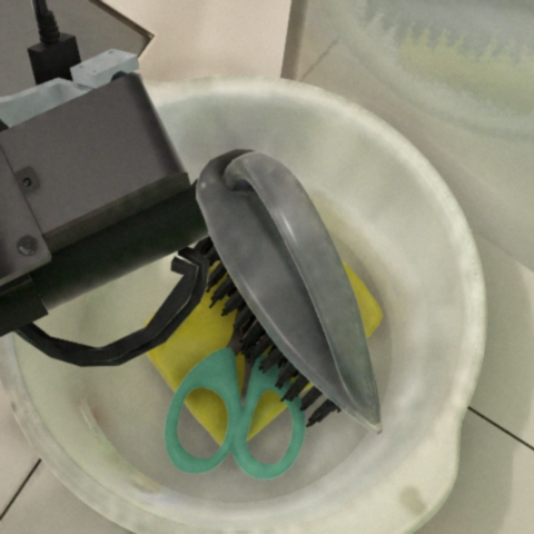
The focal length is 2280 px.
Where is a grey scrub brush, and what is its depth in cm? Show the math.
Pixel: (259, 251)
Edges: (220, 155), (330, 411)
Size in pixels = √((330 − 220)² + (411 − 155)²) = 279 px
Physical size ≈ 12.2 cm
Distance from the camera = focal length × physical size ÷ size in pixels = 2280 × 12.2 ÷ 279 = 99.7 cm
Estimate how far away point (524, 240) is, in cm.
102.9
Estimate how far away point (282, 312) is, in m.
0.975
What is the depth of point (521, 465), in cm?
103.0
